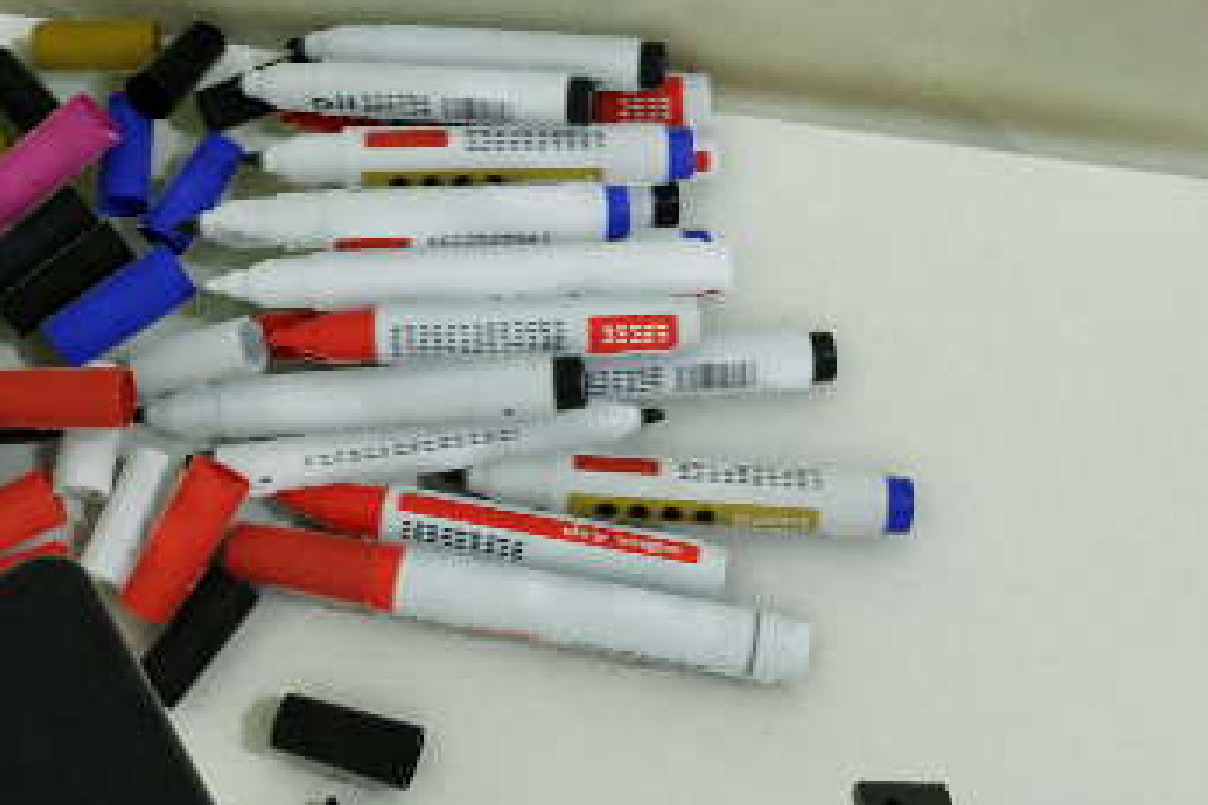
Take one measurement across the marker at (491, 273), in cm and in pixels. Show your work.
Real size ≈ 14.8 cm
Edge pixels: (203, 286), (731, 264)
Size in the image = √((731 − 203)² + (286 − 264)²) = 528 px
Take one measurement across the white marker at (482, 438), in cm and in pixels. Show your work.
Real size ≈ 12.0 cm
Edge pixels: (234, 471), (665, 415)
Size in the image = √((665 − 234)² + (471 − 415)²) = 435 px
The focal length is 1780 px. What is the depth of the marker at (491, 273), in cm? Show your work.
Depth = focal length × real size / size in the image = 1780 × 14.8 / 528 = 49.9 cm
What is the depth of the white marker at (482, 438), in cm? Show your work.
Depth = focal length × real size / size in the image = 1780 × 12.0 / 435 = 49.1 cm
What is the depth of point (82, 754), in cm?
12.5
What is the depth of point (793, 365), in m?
0.508
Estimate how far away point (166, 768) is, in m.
0.125
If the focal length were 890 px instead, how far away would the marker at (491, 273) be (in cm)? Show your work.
Depth = focal length × real size / size in the image = 890 × 14.8 / 528 = 24.9 cm
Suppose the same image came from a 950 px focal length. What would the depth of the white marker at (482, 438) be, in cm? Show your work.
Depth = focal length × real size / size in the image = 950 × 12.0 / 435 = 26.2 cm
